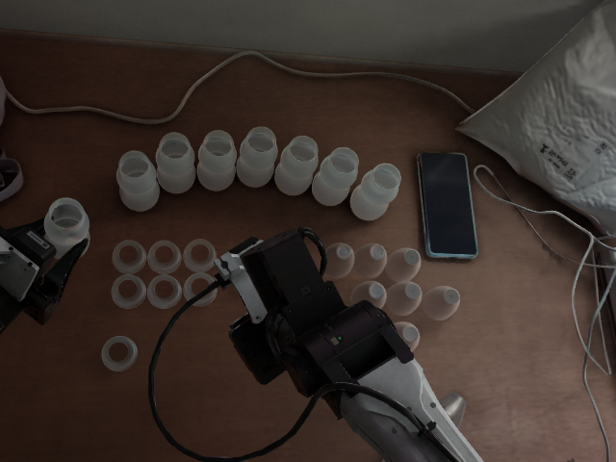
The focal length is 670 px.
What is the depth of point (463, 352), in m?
0.889
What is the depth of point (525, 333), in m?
0.908
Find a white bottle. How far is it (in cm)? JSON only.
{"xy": [304, 159], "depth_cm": 91.2}
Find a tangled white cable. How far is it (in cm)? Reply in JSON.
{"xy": [592, 243], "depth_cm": 88.9}
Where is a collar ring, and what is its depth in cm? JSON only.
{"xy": [178, 290], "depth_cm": 85.3}
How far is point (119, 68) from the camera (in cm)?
96.3
